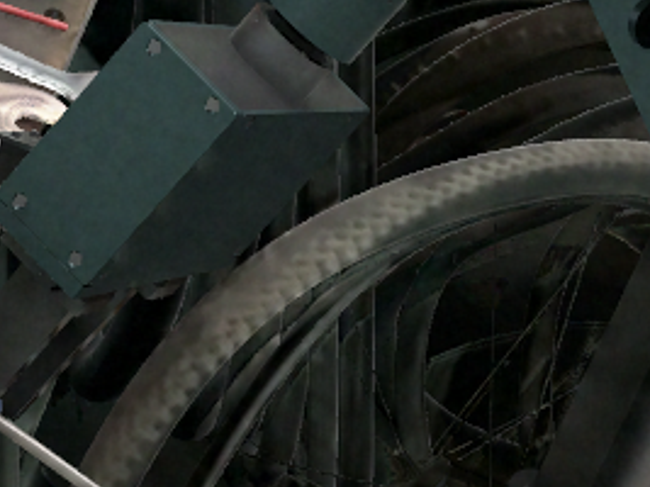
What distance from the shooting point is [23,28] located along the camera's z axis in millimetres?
1097

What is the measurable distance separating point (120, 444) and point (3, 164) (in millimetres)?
699

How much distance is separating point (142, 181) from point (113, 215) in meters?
0.015

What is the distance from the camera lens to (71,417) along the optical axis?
2358 millimetres

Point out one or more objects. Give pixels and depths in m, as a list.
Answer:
- bicycle wheel [417, 210]: 1.597 m

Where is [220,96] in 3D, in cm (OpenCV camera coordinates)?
(-3.3, -4.6, 75.4)

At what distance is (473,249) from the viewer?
2006 millimetres

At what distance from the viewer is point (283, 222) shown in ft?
5.244

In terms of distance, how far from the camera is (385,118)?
2.032m

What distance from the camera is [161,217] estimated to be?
2.556 ft

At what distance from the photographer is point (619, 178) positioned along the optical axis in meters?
1.699

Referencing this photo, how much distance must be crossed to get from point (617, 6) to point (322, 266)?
0.794 m

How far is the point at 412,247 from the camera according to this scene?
5.439 ft

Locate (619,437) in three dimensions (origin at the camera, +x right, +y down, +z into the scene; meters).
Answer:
(0.122, 0.080, 1.003)
